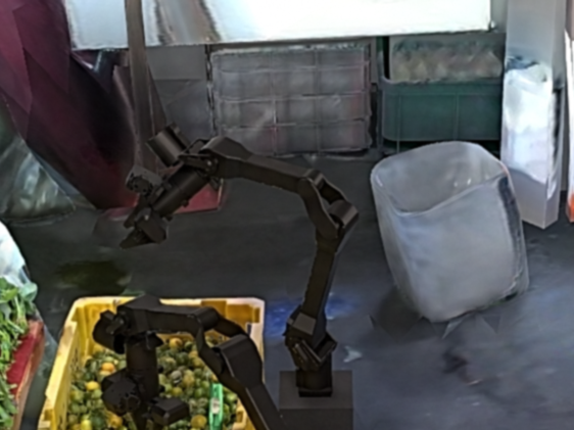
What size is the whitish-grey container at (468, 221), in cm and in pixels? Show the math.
Physical size ≈ 38.4 cm
Edge pixels: (430, 144), (472, 312)
Size in pixels = √((472 − 430)² + (312 − 144)²) = 173 px
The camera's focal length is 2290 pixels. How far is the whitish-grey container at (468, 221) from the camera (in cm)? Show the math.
Depth = focal length × physical size / size in pixels = 2290 × 38.4 / 173 = 508.3 cm
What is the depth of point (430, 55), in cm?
552.1
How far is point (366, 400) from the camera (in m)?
4.68
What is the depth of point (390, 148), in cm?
564.2
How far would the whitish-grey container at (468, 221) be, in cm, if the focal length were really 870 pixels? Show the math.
Depth = focal length × physical size / size in pixels = 870 × 38.4 / 173 = 193.1 cm
